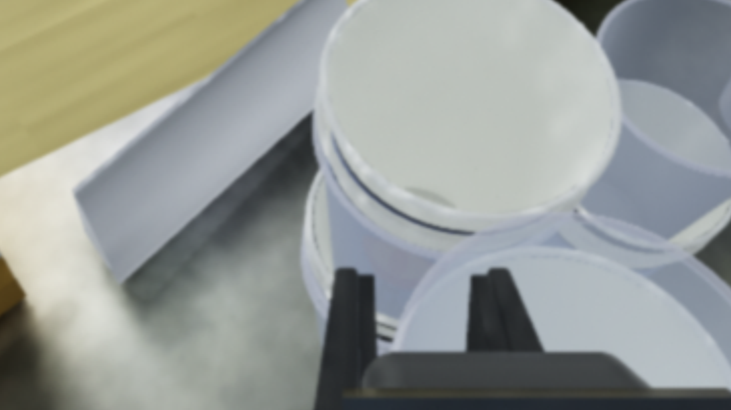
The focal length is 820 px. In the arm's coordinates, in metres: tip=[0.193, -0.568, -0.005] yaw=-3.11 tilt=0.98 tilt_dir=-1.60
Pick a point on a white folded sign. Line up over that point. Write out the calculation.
White folded sign: at (231, 105)
Where the gripper would land: (400, 363)
Offset right in the image ~ -0.062 m
Offset up in the image ~ 0.218 m
Image right, in the arm's axes = (cos(yaw), sin(yaw)) = (cos(-3.11), sin(-3.11)) = (-1.000, -0.032)
Image up, in the arm's axes = (-sin(yaw), cos(yaw)) = (0.032, -1.000)
Move = offset right * image right + offset up * image up = -0.062 * (-1.000, -0.032) + 0.218 * (0.032, -1.000) = (0.069, -0.216) m
New position = tip + move = (0.193, -0.568) + (0.069, -0.216) = (0.262, -0.784) m
Length of the move = sqrt(0.069**2 + (-0.216)**2) = 0.227 m
Lined up to begin with (within 0.02 m)? 0.227 >= 0.02, so no
